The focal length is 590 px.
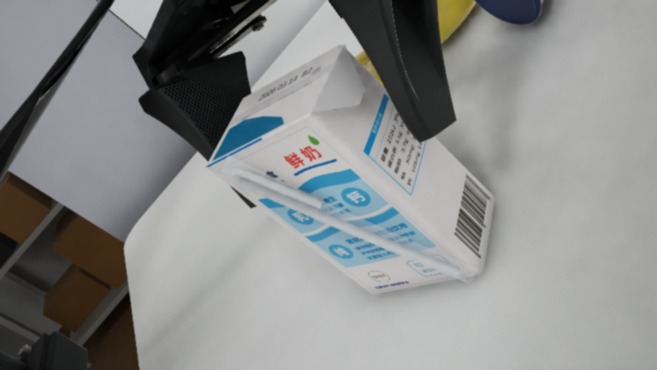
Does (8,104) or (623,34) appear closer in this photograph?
(623,34)

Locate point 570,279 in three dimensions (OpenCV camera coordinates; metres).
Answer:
(0.087, 0.034, 0.212)

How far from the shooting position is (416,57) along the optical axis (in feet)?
0.68

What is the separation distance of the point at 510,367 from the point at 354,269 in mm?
84

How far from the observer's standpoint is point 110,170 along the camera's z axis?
0.67 metres

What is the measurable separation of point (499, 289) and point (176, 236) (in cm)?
36.6

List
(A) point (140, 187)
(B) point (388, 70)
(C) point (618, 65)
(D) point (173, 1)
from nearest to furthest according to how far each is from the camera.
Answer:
(B) point (388, 70), (D) point (173, 1), (C) point (618, 65), (A) point (140, 187)

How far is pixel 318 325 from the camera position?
0.990ft

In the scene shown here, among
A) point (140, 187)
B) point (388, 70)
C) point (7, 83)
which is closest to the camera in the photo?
point (388, 70)

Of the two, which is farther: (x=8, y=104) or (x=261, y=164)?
(x=8, y=104)

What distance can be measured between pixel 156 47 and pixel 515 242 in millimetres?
177

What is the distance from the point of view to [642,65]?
25.2 centimetres

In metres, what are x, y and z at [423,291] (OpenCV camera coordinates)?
(0.042, 0.047, 0.263)

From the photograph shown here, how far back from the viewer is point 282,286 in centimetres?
35.1

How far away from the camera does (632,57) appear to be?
260mm

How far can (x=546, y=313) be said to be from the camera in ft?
0.69

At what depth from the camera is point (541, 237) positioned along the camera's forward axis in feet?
0.77

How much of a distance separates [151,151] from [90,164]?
68 mm

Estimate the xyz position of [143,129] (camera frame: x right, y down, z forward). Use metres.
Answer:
(-0.211, -0.063, 0.672)

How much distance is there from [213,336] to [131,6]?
1.349ft

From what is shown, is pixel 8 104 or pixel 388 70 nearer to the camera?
pixel 388 70

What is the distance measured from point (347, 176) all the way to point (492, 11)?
18.9 centimetres

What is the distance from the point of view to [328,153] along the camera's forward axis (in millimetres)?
209
